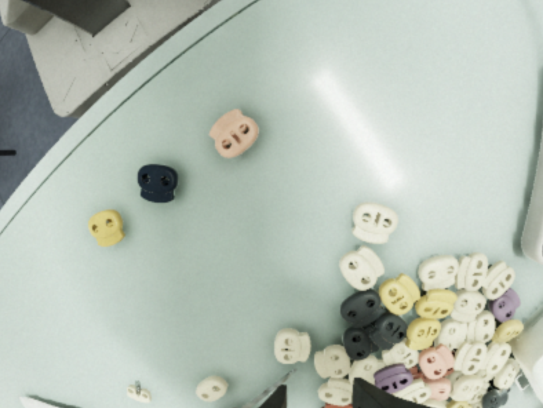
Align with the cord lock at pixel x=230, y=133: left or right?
Left
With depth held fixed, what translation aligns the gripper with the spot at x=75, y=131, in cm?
Left: 12.1 centimeters, up: 11.5 centimeters
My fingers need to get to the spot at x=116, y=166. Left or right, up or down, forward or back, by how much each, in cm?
Left: 9.5 centimeters, up: 9.8 centimeters, forward: 1.8 centimeters
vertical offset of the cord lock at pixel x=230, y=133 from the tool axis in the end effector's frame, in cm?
Up: 11.2 centimeters
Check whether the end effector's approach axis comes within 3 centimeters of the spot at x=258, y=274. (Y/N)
N
